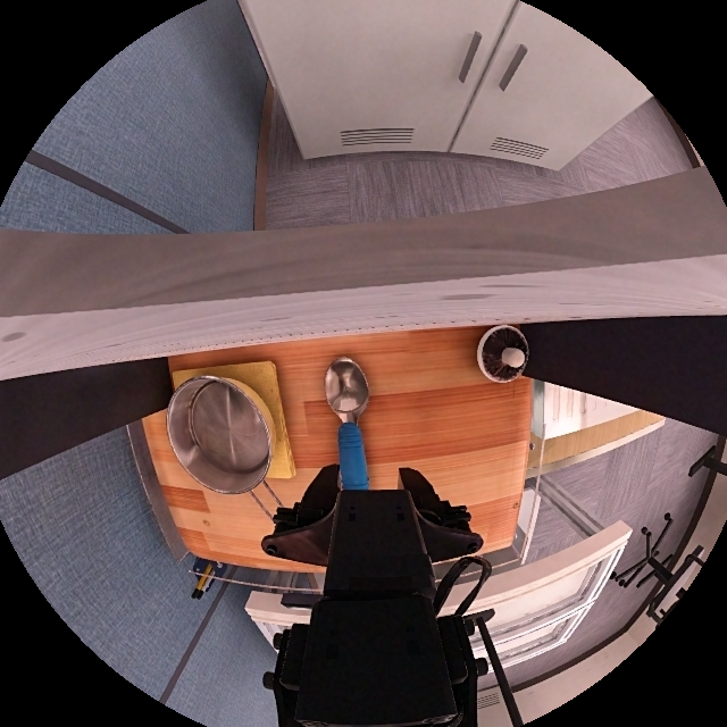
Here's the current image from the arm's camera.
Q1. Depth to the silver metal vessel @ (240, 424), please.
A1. Approximately 8.4 inches.

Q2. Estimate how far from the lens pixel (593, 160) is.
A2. Its depth is about 25.6 inches.

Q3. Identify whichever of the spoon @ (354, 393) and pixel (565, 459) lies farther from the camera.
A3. It would be pixel (565, 459).

